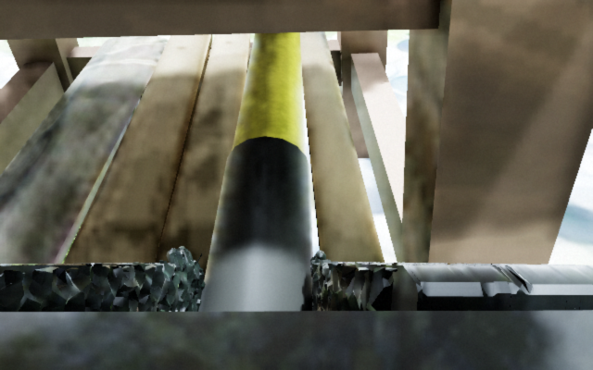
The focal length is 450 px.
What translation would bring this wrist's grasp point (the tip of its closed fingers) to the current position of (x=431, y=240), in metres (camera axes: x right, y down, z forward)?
(0.043, -0.011, 0.003)

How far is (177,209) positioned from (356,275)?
0.140m

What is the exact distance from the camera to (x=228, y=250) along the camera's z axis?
0.106m

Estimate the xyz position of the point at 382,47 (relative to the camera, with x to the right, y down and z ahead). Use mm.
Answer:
(58, -93, 301)

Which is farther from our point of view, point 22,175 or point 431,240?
point 22,175

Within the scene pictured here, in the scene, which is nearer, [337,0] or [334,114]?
[337,0]

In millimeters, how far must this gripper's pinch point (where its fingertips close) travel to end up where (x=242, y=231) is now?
14

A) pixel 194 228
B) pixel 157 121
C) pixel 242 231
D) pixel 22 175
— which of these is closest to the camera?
pixel 242 231

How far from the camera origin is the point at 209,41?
30.2 centimetres

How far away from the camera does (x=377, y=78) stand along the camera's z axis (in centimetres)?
27.6

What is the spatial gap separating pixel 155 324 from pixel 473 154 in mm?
85

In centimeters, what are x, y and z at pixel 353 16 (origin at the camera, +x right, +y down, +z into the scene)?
(1.1, -3.2, 8.5)

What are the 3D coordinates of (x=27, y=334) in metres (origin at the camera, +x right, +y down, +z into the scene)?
(-0.014, 0.008, 0.024)

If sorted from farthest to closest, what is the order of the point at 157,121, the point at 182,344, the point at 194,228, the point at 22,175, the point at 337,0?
the point at 157,121, the point at 22,175, the point at 194,228, the point at 337,0, the point at 182,344

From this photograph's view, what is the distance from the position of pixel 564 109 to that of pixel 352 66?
22.2 centimetres

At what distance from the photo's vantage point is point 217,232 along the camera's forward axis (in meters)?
0.115

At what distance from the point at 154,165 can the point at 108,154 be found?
33 mm

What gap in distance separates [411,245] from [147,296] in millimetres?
87

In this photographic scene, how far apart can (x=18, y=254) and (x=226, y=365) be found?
170mm

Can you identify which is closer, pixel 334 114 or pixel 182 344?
pixel 182 344

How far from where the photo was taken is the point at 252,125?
142 millimetres

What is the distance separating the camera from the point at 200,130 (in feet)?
0.704

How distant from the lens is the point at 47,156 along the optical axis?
0.205m

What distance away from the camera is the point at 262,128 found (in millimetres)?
140

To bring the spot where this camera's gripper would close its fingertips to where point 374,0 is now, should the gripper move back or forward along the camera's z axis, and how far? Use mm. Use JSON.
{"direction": "back", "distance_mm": 23}

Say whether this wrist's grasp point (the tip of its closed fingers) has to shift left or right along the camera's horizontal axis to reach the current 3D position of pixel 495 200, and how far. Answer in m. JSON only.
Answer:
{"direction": "right", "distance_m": 0.055}

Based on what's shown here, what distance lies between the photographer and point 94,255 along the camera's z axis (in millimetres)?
155
